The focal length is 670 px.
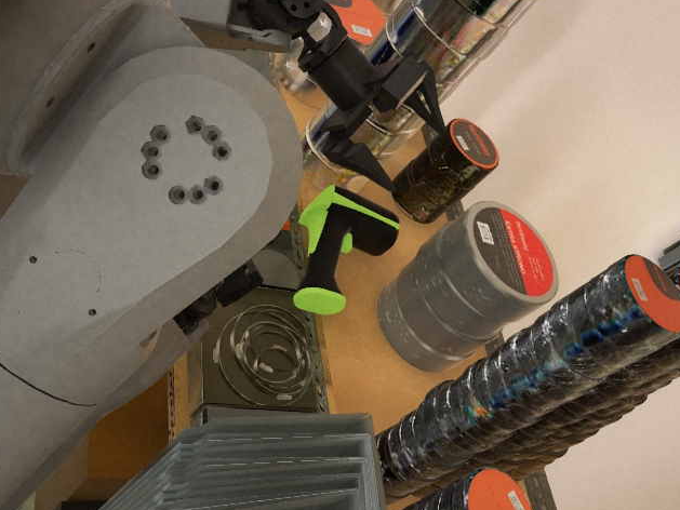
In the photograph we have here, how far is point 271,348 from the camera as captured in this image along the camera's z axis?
54.25 inches

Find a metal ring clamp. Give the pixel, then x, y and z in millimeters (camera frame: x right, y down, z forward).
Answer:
[284, 331], at (-116, 160, 1409)

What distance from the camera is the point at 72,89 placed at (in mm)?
346

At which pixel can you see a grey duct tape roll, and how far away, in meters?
(525, 273), 0.810 meters

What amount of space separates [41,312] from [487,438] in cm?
43.0

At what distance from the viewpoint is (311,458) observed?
63.1 centimetres

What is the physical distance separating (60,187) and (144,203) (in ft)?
0.14

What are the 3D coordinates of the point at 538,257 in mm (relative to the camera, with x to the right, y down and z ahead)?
(250, 3, 843)

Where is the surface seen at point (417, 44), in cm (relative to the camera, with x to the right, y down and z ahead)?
(9.4, -25.5, 81.3)

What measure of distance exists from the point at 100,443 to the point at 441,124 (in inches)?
36.68

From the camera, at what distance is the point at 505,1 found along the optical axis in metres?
0.75

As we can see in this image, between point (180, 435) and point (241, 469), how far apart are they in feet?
0.24

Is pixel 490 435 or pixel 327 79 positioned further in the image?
pixel 327 79

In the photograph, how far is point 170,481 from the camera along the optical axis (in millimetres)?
588

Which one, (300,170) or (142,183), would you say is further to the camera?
(300,170)

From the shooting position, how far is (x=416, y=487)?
2.339 feet

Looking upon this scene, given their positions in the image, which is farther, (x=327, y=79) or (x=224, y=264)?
(x=327, y=79)

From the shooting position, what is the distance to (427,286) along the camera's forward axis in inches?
32.90

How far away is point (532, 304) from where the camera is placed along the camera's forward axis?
786 millimetres
